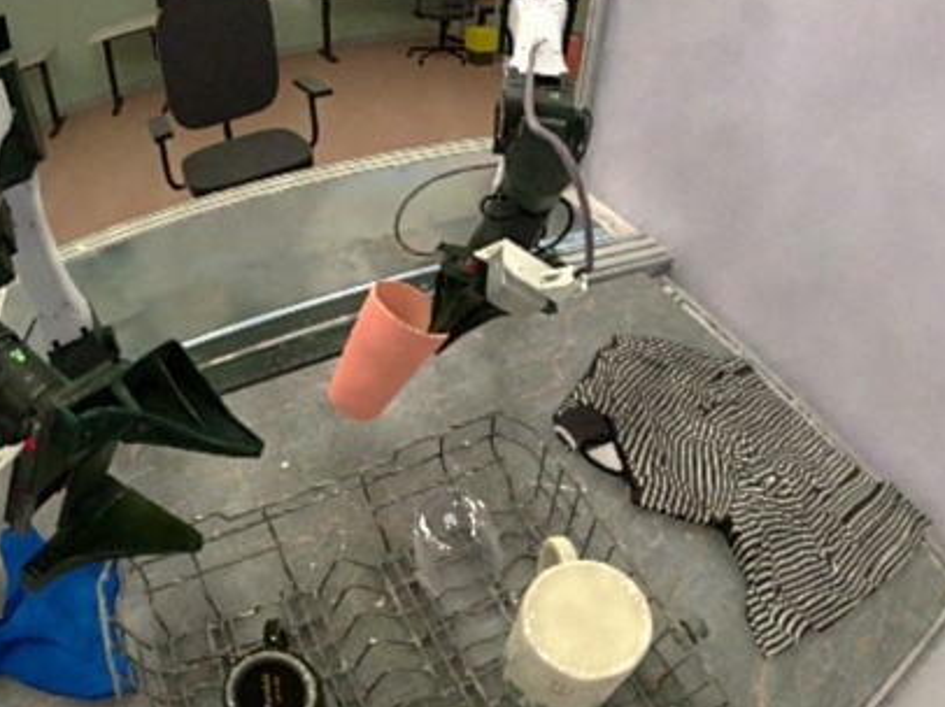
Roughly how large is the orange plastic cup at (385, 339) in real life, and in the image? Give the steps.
Real span: about 14.3 cm
Endpoints: (333, 402), (424, 295)
Span in pixels = sqrt((424 - 333)^2 + (402 - 295)^2) = 140 px
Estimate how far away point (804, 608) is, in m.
0.547
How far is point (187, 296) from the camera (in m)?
0.797
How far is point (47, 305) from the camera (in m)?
0.458
